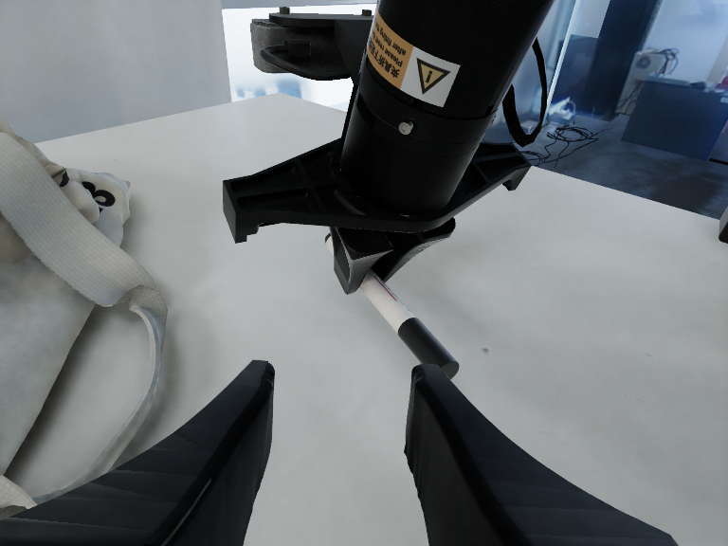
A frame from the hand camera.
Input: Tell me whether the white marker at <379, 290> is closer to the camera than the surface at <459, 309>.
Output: yes
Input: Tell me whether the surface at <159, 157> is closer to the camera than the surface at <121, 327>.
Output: no
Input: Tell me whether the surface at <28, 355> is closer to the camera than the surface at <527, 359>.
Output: yes
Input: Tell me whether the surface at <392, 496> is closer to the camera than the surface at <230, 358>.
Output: yes
